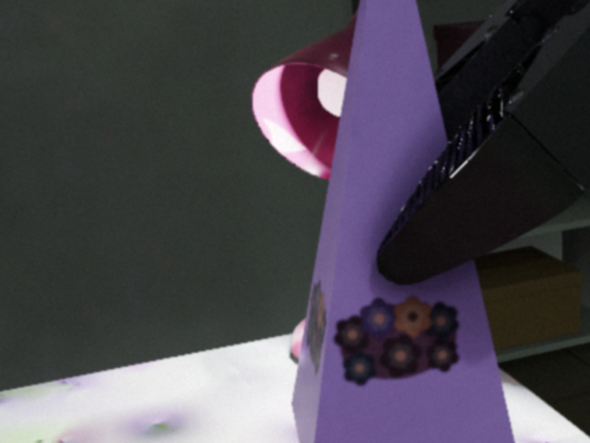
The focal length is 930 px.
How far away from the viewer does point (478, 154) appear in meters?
0.211

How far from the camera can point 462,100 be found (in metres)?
0.275

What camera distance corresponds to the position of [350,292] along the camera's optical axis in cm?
24.3

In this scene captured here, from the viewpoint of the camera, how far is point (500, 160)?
211 millimetres

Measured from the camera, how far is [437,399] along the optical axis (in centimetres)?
24.5

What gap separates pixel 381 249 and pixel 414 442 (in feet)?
0.175

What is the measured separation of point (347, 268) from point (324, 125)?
51.6cm

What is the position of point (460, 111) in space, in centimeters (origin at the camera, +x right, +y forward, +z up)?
(4.9, 27.6, 3.3)

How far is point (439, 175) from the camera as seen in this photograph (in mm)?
227

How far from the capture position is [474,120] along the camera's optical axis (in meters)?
0.229

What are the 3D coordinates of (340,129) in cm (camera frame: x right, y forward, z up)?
(1.3, 25.9, 2.5)

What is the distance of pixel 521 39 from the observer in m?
0.275

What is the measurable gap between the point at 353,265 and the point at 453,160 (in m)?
0.040

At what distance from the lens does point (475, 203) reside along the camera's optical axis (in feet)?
0.716

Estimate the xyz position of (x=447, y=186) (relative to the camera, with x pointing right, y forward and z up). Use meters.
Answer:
(0.036, 0.218, 0.008)
